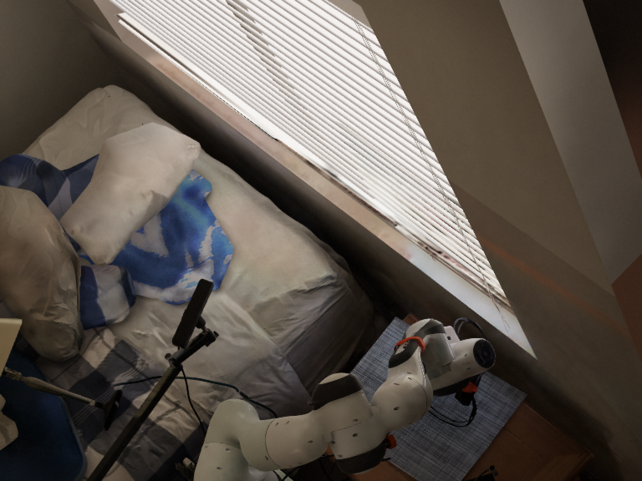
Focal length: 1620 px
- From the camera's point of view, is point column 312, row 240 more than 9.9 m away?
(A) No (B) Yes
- (A)
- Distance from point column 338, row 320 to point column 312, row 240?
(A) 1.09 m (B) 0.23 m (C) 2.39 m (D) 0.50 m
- (B)
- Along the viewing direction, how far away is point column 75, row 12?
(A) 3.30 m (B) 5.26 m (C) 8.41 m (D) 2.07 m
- (B)
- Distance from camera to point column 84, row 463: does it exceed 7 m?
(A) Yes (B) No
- (B)
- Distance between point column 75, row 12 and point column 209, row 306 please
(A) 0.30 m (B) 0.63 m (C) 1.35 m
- (C)
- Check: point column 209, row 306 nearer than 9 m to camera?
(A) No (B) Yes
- (B)
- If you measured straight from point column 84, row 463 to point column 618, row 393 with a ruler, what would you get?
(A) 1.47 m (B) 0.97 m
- (A)
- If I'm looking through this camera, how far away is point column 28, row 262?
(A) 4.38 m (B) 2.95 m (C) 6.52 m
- (A)
